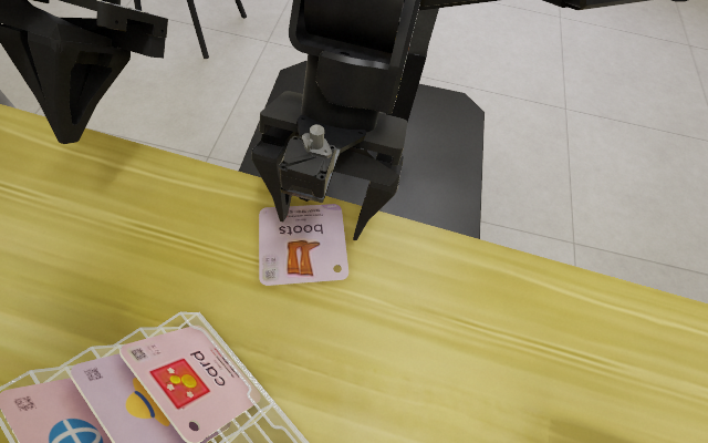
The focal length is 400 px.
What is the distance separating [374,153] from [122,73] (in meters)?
1.04

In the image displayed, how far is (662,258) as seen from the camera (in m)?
1.28

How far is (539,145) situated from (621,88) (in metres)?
0.54

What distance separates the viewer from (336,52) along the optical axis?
25.0 cm

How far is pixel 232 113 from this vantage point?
141.1 centimetres

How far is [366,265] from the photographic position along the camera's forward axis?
1.220ft

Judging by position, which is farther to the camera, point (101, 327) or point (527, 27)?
point (527, 27)

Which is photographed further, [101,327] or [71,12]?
[71,12]

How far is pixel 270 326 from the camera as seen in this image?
0.34 metres

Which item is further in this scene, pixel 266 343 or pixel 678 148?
pixel 678 148

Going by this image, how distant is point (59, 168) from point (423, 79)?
1.41 meters

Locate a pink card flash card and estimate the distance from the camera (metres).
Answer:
[170,371], 0.268 metres

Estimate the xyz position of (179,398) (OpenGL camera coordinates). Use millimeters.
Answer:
(-110, -111, -255)

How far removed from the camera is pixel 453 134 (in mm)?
1111

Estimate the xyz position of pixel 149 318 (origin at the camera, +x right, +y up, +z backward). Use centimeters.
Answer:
(-16.8, -7.9, -33.2)

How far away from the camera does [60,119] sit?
0.28 m

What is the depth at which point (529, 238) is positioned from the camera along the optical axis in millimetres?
1270

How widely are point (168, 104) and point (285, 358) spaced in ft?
4.37
